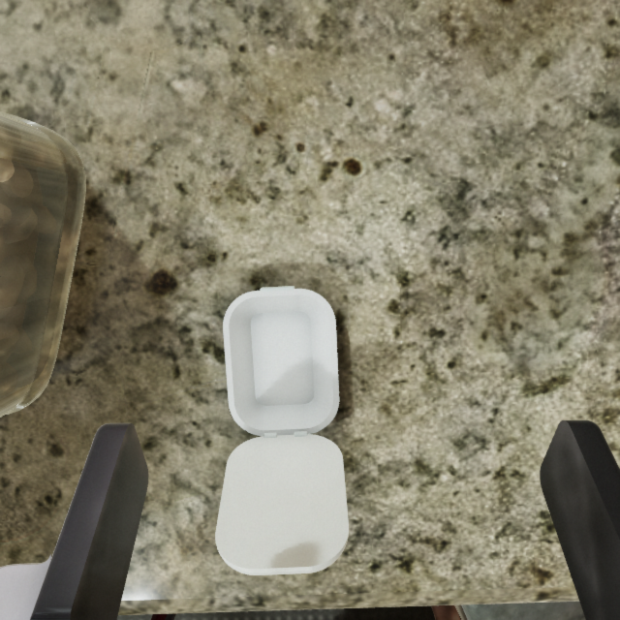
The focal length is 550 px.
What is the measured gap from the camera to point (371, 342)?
9.12 inches

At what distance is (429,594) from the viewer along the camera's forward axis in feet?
0.814

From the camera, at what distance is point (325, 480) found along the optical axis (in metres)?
0.204

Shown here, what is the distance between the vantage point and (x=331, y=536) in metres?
0.183

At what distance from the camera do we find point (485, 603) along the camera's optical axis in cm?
25.2

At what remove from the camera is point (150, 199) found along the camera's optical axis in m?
0.224

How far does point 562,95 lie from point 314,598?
24.0 centimetres

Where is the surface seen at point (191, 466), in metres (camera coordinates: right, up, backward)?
(-0.052, -0.069, -0.240)

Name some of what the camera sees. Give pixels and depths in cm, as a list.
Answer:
- white pill box [288,481]: 20.4 cm

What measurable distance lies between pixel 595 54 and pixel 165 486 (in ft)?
0.827

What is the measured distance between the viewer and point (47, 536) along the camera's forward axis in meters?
0.245

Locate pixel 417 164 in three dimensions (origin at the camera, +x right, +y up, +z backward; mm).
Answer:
(43, 59, -221)

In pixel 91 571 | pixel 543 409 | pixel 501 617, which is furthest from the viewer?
pixel 501 617

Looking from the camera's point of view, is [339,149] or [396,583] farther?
[396,583]

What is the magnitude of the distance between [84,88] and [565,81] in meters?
0.191

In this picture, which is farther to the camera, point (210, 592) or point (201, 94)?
point (210, 592)

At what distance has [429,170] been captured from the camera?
0.221m

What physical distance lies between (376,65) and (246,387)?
0.140m
